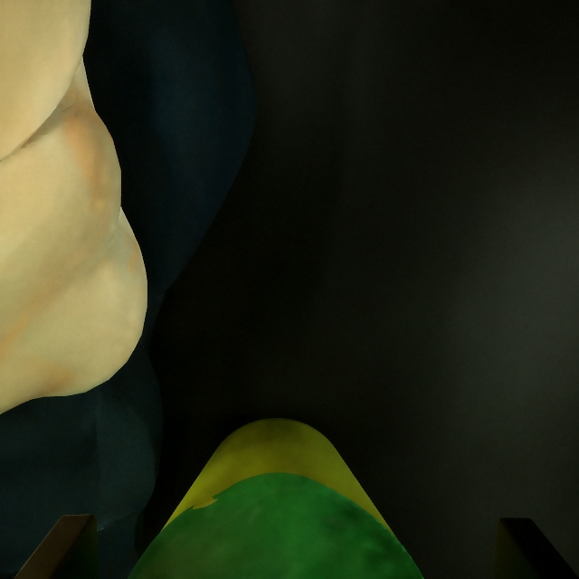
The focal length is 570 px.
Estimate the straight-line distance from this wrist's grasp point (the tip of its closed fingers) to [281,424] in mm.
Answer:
72

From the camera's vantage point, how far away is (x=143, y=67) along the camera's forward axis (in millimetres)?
142

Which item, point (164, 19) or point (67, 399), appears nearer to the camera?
point (164, 19)

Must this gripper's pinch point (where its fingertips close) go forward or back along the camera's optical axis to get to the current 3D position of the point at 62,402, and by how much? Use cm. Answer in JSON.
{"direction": "forward", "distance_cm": 4.1}

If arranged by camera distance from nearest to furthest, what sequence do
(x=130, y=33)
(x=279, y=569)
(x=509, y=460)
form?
1. (x=279, y=569)
2. (x=130, y=33)
3. (x=509, y=460)

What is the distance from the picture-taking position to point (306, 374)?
0.722 feet

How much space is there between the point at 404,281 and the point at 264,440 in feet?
0.261

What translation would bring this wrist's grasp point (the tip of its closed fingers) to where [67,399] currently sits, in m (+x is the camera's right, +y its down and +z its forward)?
(-0.070, -0.022, 0.041)

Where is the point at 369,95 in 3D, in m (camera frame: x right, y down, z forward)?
(0.029, -0.070, 0.207)

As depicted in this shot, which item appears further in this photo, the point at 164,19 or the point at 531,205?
the point at 531,205

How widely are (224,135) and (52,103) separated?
0.053m

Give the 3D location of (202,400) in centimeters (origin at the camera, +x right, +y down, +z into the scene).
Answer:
(-3.4, 4.3, 22.0)

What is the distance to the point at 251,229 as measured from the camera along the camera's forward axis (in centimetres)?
21.2

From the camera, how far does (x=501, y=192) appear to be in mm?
213

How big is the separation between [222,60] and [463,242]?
0.109 metres

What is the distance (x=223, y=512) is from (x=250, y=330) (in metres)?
0.094

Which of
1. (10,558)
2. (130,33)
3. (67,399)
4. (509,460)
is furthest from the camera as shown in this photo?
(509,460)

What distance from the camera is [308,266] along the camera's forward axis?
21.5cm

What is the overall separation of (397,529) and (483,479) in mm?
40

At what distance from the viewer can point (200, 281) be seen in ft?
0.704

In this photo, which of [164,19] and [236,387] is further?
[236,387]

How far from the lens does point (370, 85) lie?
0.207 m

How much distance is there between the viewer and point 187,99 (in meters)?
0.148

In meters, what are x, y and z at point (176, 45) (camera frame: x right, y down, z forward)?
(-0.029, -0.062, 0.145)

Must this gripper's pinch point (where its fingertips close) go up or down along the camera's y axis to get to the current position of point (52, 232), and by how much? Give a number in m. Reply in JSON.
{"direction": "up", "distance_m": 0.069}

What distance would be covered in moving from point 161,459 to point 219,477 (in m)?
0.073

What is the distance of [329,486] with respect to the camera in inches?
5.80
